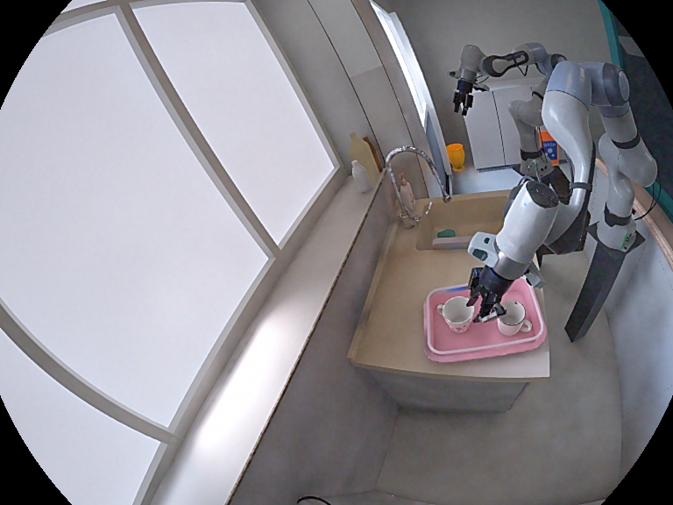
What's the distance from my viewpoint to the beige-yellow bottle near (370, 166)? ~44 inches
What's the distance from my viewpoint to the chrome tap near (414, 221)? ~42 inches
What's the distance from my viewpoint to the white mug near (451, 314)? ~27 inches
What's the distance from my viewpoint to point (203, 362)? ~24 inches
What's the distance from my viewpoint to point (461, 425)? ~38 inches
